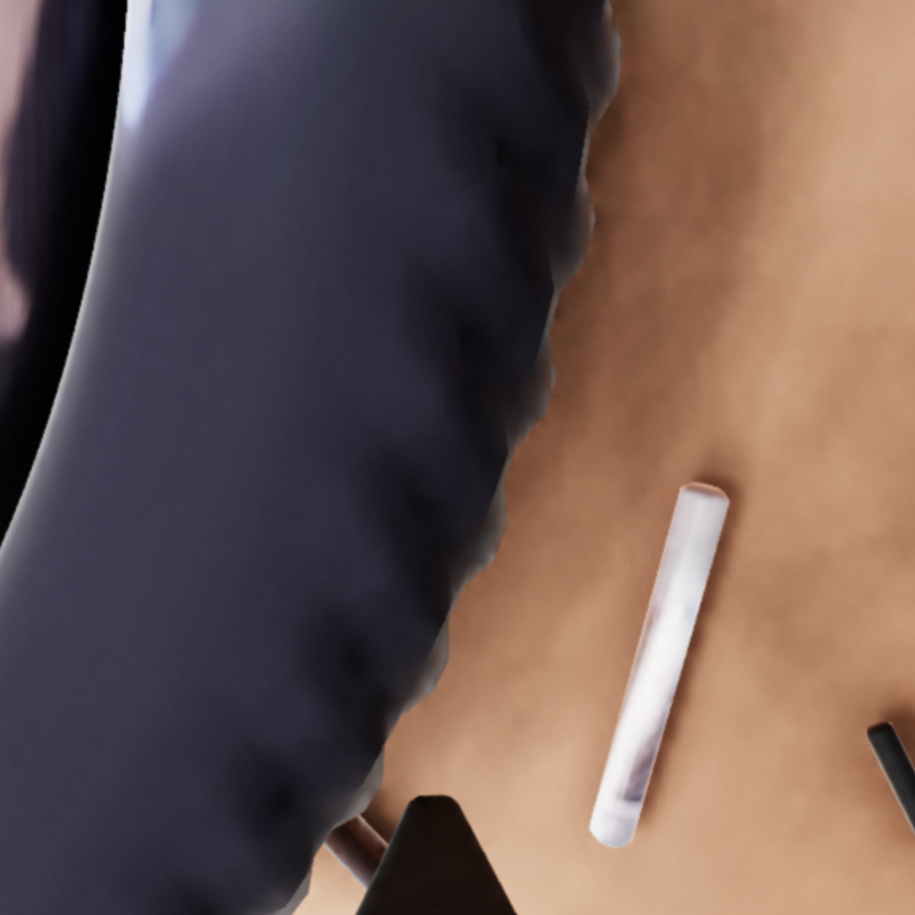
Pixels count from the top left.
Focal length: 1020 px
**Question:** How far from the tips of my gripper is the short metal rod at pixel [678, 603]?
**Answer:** 64 mm.

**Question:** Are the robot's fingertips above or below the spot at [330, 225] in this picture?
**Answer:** Below.

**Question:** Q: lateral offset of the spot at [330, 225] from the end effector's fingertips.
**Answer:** Left 9 mm.

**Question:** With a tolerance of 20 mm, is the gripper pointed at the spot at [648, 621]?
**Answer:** No.

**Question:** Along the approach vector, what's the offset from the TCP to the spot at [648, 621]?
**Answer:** 54 mm.

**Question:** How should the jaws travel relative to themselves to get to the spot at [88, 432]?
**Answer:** Left 33 mm / up 43 mm / forward 8 mm.

